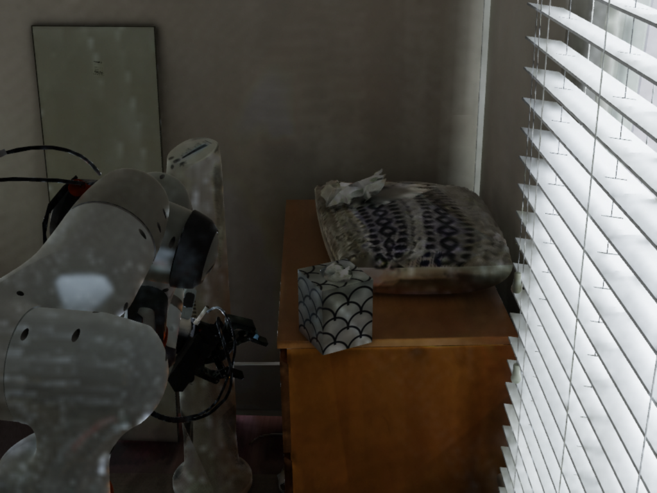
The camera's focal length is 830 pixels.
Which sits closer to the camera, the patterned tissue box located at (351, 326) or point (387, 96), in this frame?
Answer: patterned tissue box located at (351, 326)
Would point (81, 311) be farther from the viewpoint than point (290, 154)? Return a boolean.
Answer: False
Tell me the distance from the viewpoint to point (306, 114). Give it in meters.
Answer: 2.36
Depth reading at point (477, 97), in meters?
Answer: 2.32
